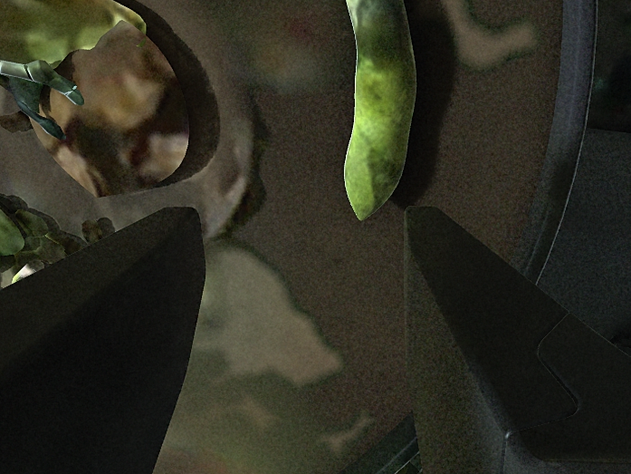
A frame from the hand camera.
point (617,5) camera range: 41.7 cm.
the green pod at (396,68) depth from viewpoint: 13.1 cm.
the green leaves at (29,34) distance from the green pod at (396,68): 6.8 cm.
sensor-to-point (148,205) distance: 16.1 cm.
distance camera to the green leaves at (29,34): 14.2 cm.
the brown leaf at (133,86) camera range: 14.3 cm.
